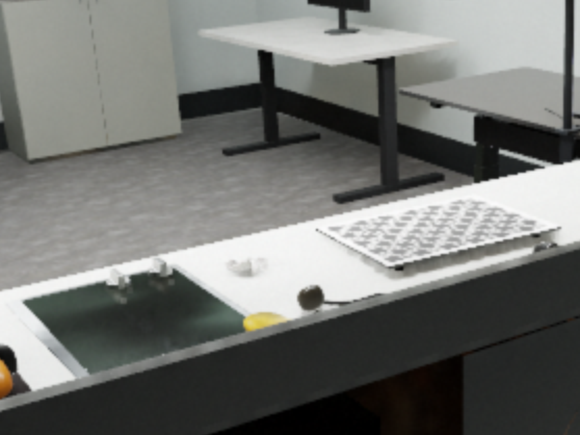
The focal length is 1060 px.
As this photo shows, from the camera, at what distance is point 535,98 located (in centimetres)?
345.2

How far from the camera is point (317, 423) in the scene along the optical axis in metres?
1.663

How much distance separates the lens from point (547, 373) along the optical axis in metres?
1.695

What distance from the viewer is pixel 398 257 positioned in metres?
1.879

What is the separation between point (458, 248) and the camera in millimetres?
1900

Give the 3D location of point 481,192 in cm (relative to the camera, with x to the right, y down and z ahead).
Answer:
(41.7, -5.3, 230.1)

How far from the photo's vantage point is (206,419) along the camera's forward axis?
4.507 ft

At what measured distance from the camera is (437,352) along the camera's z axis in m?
1.545

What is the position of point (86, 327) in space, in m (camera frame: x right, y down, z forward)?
(-0.326, 0.178, 1.701)

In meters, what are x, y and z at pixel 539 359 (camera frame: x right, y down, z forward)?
(0.403, 0.228, 1.677)

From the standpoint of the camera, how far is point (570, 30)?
9.527ft

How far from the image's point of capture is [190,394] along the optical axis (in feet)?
4.436
